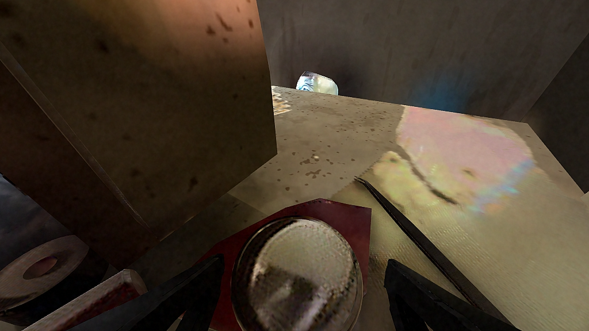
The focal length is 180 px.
- Is the surface at (343,306) further away from the camera than the long dark tweezers at (442,261)? Reply YES or NO.
- NO
- Can you tell how far the surface at (306,72) is from the camera?
- 102.4 cm
- Checking: how far is the short round cylinder at (299,261) from my camera right now?
- 8.6 cm
- depth of the surface at (213,96)
- 8.0 cm
- please estimate depth for the surface at (343,295)
- 7.4 cm
- How far from the camera would you say the surface at (0,65) is?
- 6.2 cm
- In three-dimensional space, how far apart are the long dark tweezers at (442,261) and the short round cylinder at (299,261)?
- 9.2 cm
